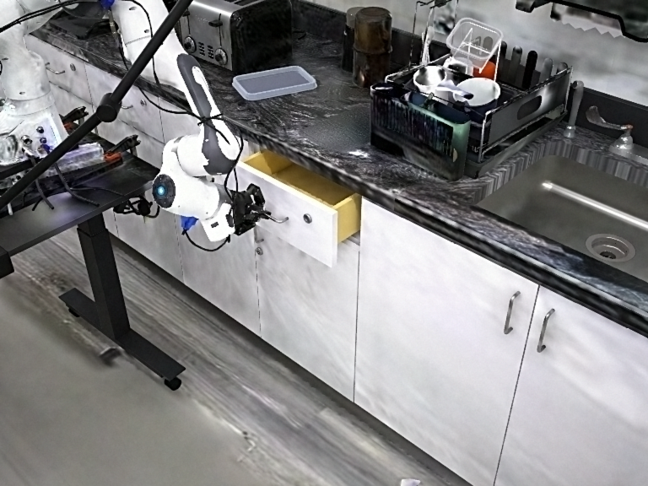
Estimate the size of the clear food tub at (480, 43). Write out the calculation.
Physical size ≈ 11.1 cm
Edge pixels: (450, 33), (495, 51)
Apparent size = √((495 - 450)² + (51 - 33)²) = 48 px
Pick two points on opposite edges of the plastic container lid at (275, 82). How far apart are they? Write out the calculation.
Physical size ≈ 22.4 cm
Edge pixels: (236, 89), (312, 76)
Apparent size = √((312 - 236)² + (89 - 76)²) = 77 px
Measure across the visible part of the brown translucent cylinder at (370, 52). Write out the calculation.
Physical size ≈ 10.4 cm
Edge pixels: (353, 52), (390, 53)
Apparent size = √((390 - 353)² + (53 - 52)²) = 37 px
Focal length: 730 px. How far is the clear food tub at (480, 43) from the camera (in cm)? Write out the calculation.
Distance = focal length × physical size / apparent size = 730 × 11.1 / 48 = 168.8 cm
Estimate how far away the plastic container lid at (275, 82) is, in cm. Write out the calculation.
Distance = focal length × physical size / apparent size = 730 × 22.4 / 77 = 212.4 cm
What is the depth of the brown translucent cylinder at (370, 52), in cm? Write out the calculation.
Distance = focal length × physical size / apparent size = 730 × 10.4 / 37 = 205.2 cm
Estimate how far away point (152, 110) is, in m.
2.232
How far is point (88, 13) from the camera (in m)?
1.507
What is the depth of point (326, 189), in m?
1.956
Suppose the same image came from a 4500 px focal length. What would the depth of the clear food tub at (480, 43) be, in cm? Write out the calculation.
Distance = focal length × physical size / apparent size = 4500 × 11.1 / 48 = 1040.6 cm
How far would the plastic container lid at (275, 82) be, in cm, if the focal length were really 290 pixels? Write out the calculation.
Distance = focal length × physical size / apparent size = 290 × 22.4 / 77 = 84.4 cm
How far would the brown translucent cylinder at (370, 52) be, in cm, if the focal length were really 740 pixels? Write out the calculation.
Distance = focal length × physical size / apparent size = 740 × 10.4 / 37 = 208.0 cm
